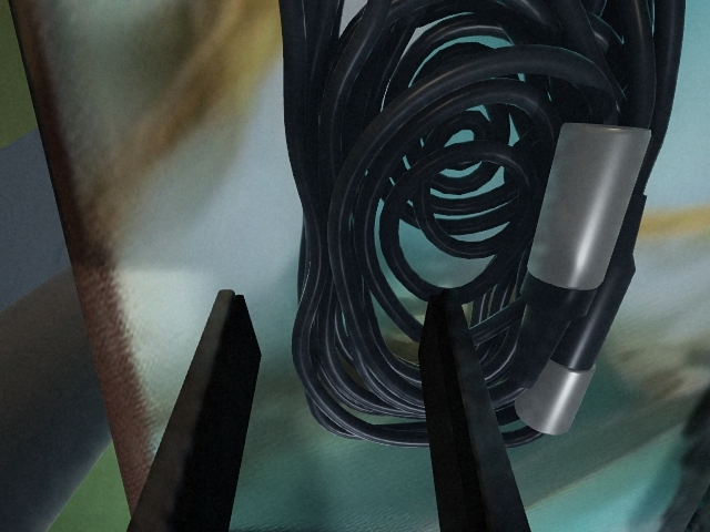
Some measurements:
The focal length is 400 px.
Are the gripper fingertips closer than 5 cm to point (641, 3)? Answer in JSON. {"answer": false}
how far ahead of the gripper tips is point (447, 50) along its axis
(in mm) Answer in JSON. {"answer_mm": 56}
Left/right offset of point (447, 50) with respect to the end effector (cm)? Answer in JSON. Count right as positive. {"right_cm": 3.1}
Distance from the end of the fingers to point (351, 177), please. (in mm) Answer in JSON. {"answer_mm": 42}
